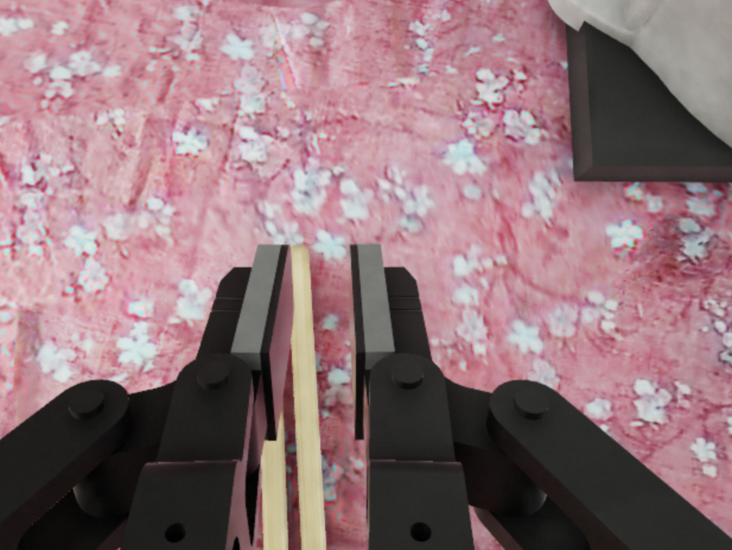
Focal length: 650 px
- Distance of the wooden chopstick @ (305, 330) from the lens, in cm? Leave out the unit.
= 19.6
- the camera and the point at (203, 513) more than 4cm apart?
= Yes
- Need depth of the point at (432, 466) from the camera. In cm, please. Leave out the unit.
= 8.5
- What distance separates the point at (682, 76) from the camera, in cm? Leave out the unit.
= 19.0
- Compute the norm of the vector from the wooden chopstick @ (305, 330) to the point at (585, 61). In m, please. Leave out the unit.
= 0.119
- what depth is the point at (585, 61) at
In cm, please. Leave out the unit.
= 19.9
